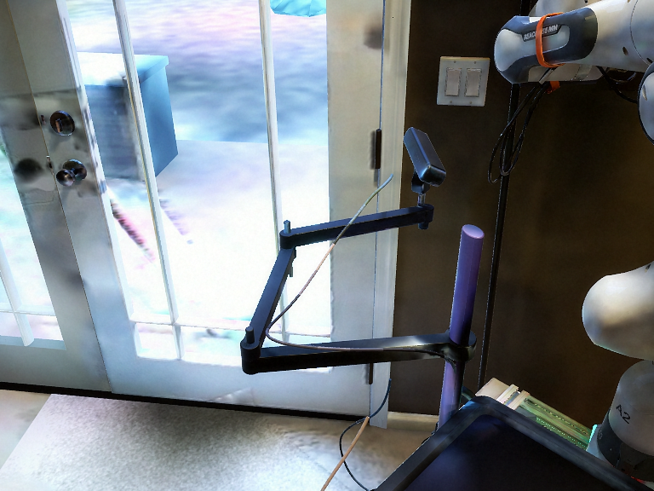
camera range to the black floor lamp @ 501,222:
5 ft
estimated depth of the spot at pixel 268,378:
7 ft
Distance (the spot at pixel 411,154, the spot at pixel 506,111):
2 ft
the black floor lamp @ 501,222 to the spot at pixel 268,378 dist:
3 ft
the spot at pixel 551,277 depth from viewpoint:
6 ft
d(the spot at pixel 386,71, the spot at pixel 596,72):
2 ft
